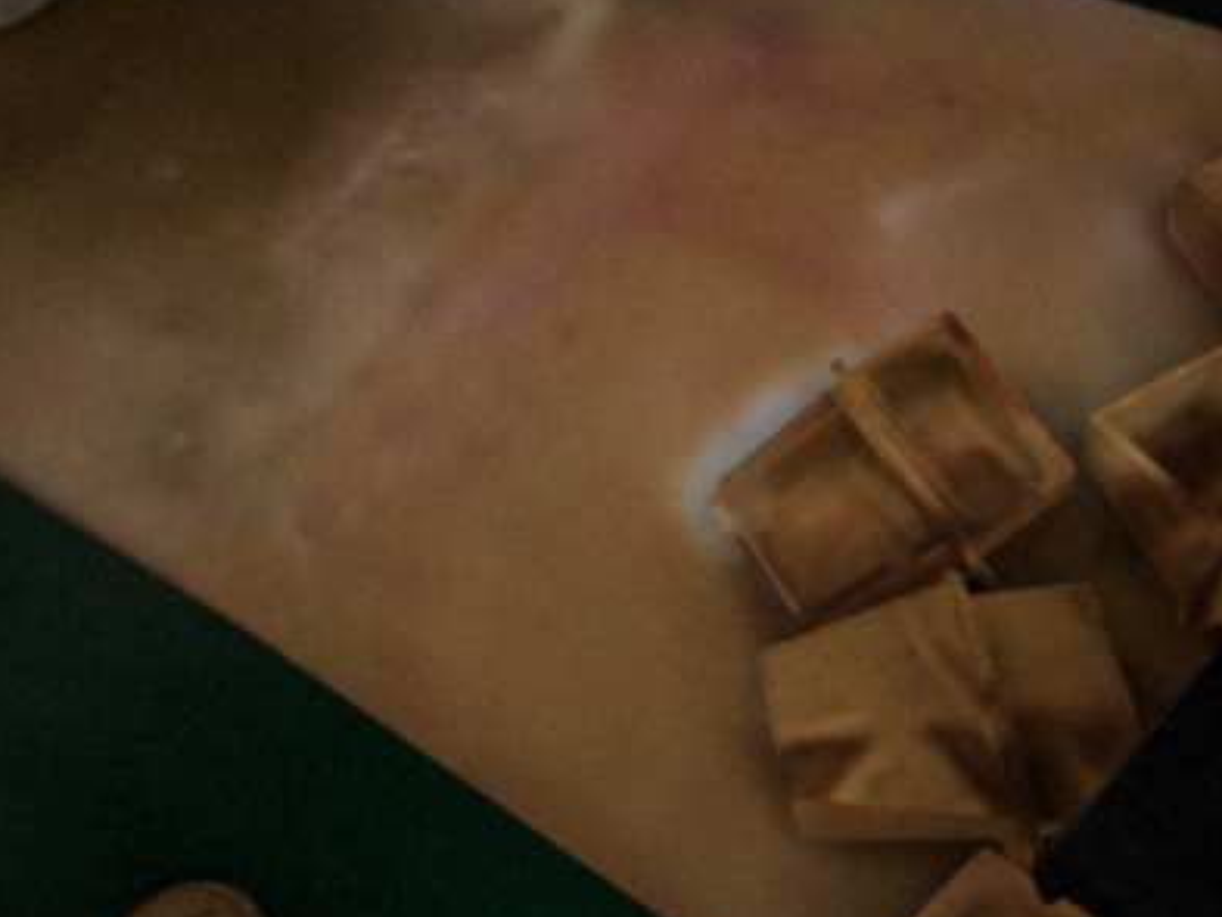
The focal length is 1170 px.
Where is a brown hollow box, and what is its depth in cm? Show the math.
Position in the image: (893, 433)
Endpoints: (759, 593), (1014, 391)
Span in the image = √((1014 - 759)² + (593 - 391)²) = 325 px
True span ≈ 8.7 cm
Depth = focal length · true span / span in the image = 1170 · 8.7 / 325 = 31.3 cm
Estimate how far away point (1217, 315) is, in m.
0.352
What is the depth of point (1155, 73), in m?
0.393
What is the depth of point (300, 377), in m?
0.395
